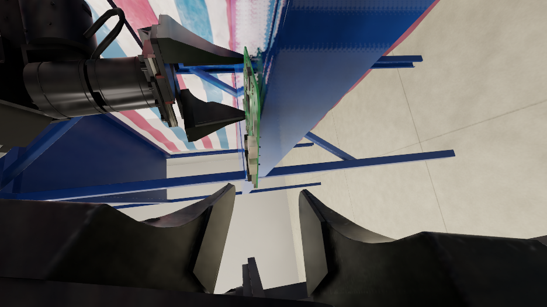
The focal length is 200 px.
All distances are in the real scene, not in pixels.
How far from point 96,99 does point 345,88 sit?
0.803ft

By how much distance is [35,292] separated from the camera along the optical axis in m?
0.024

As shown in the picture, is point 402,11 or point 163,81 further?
point 163,81

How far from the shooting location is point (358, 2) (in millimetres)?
71

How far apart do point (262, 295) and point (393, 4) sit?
0.792ft

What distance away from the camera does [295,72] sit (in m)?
0.105

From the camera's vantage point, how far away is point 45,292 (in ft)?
0.079

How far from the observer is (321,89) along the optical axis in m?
0.126

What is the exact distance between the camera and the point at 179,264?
0.216 ft

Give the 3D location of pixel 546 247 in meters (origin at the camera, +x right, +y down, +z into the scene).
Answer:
(0.043, 0.015, 0.033)

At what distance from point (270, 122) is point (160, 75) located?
11.7cm

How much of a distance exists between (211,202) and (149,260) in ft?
0.168

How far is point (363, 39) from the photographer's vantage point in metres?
0.089

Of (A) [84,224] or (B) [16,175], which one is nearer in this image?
(A) [84,224]

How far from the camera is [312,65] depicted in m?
0.101

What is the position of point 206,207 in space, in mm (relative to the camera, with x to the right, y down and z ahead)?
(-33, 26, 92)

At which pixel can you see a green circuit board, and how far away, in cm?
(249, 78), 15.6 cm

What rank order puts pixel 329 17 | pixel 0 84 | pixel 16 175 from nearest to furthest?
pixel 329 17
pixel 0 84
pixel 16 175
